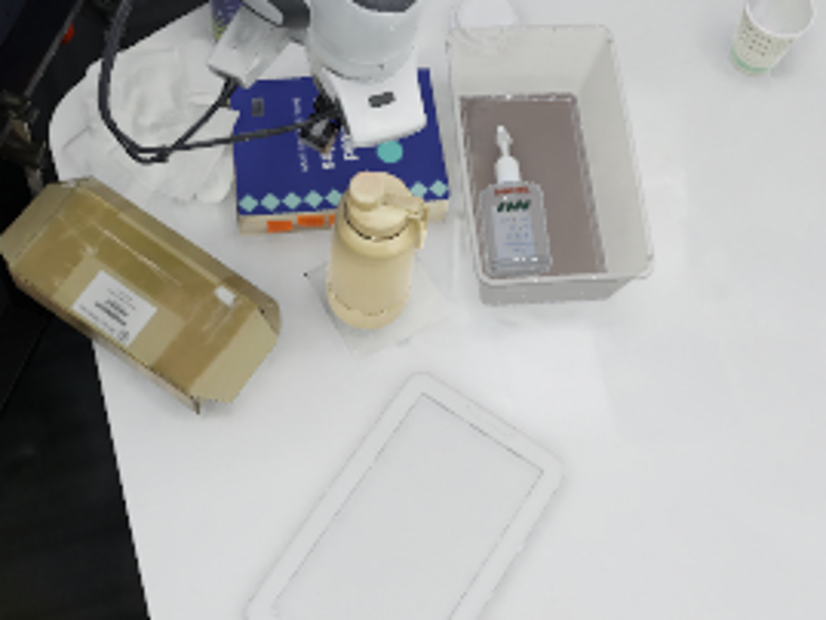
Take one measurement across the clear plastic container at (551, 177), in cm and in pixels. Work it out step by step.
Real size ~ 32.9 cm
Endpoints: (529, 24), (569, 300)
Apparent size = sqrt((569 - 529)**2 + (300 - 24)**2) = 279 px
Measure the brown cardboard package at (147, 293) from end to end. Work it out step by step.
Real size ~ 31.2 cm
Endpoints: (26, 208), (254, 369)
Apparent size = sqrt((254 - 26)**2 + (369 - 208)**2) = 279 px
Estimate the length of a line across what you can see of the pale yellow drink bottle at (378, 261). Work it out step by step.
Real size ~ 8.3 cm
Endpoints: (331, 254), (411, 267)
Apparent size = sqrt((411 - 331)**2 + (267 - 254)**2) = 81 px
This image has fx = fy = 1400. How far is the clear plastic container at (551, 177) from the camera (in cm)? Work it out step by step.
Depth = focal length * real size / apparent size = 1400 * 32.9 / 279 = 165.1 cm
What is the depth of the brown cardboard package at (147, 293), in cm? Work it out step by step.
Depth = focal length * real size / apparent size = 1400 * 31.2 / 279 = 156.6 cm
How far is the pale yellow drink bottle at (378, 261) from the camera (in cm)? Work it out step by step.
Depth = focal length * real size / apparent size = 1400 * 8.3 / 81 = 143.5 cm
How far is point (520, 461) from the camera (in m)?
1.517
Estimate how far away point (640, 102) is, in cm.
174.8
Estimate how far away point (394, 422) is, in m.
1.516
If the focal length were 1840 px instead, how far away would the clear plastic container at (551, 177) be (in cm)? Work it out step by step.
Depth = focal length * real size / apparent size = 1840 * 32.9 / 279 = 217.0 cm
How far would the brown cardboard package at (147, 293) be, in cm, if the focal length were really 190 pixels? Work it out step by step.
Depth = focal length * real size / apparent size = 190 * 31.2 / 279 = 21.2 cm
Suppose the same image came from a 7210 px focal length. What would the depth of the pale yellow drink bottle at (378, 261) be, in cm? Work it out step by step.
Depth = focal length * real size / apparent size = 7210 * 8.3 / 81 = 738.8 cm
